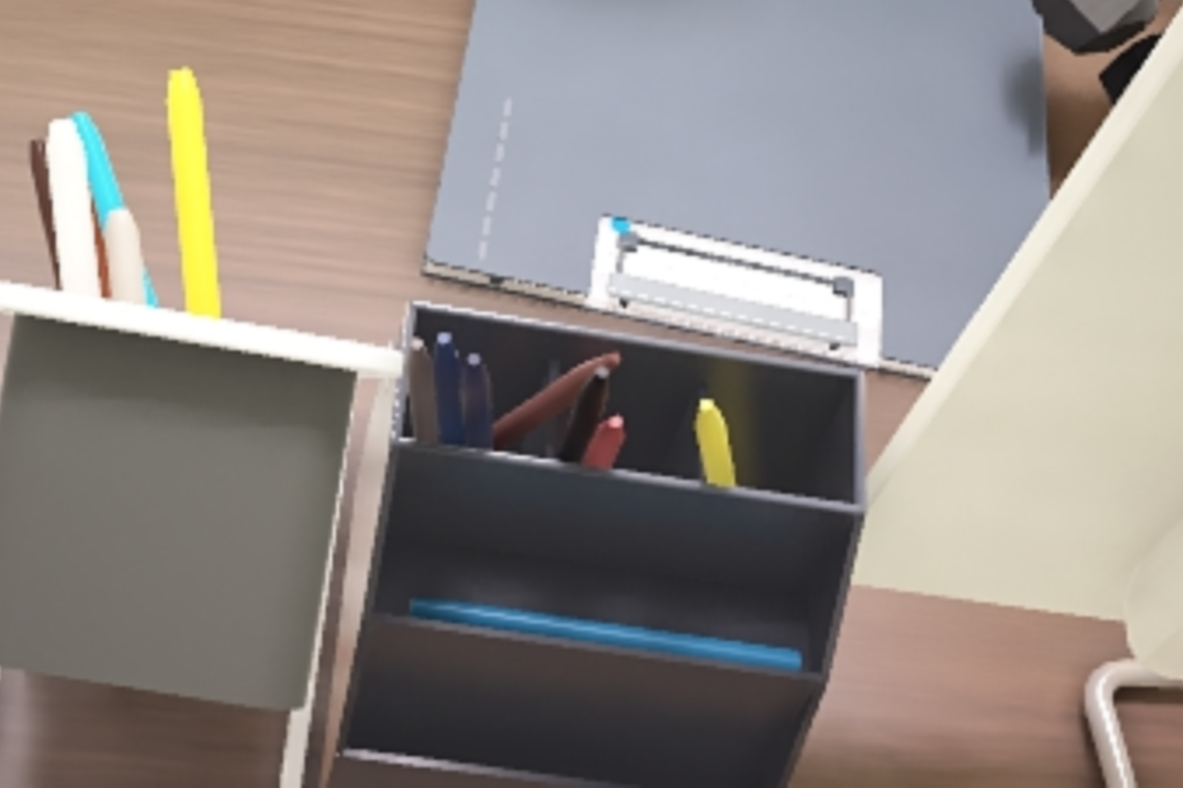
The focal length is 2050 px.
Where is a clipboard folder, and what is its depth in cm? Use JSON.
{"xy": [838, 117], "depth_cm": 82.6}
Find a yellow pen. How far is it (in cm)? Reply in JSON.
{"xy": [194, 201], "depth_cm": 53.3}
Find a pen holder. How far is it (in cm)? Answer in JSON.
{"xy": [152, 488], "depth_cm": 47.9}
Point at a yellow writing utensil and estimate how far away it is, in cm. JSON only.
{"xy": [705, 429], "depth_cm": 49.8}
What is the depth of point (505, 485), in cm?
54.7
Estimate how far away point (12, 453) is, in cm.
47.9
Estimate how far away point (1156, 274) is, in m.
0.468
